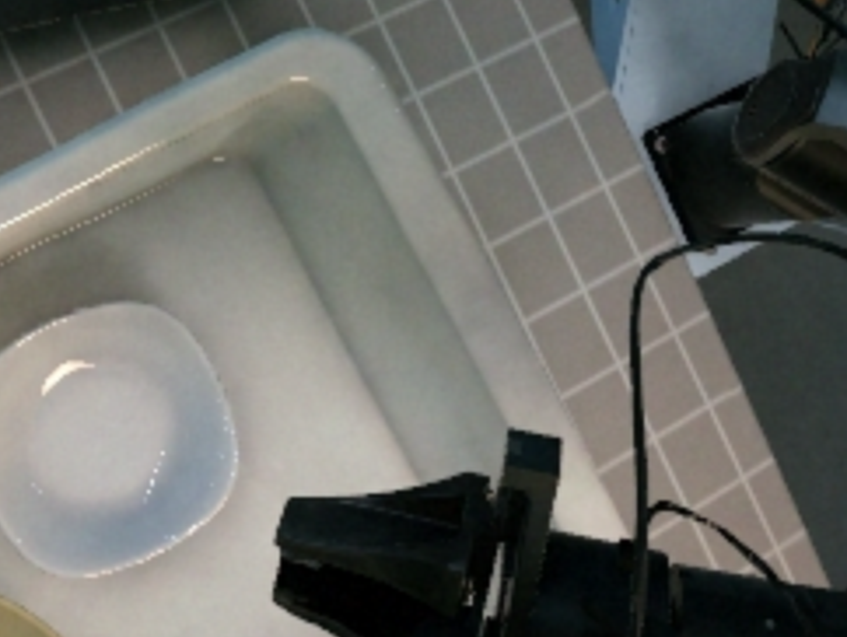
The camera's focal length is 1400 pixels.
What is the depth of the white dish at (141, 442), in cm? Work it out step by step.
Real span ≈ 12.7 cm
Opposite edges: (44, 322), (159, 552)
Apparent span = √((159 - 44)² + (552 - 322)²) = 257 px
Distance = focal length × real span / apparent span = 1400 × 12.7 / 257 = 69.2 cm
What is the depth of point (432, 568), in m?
0.484
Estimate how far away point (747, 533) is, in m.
0.824
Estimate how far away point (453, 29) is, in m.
0.804
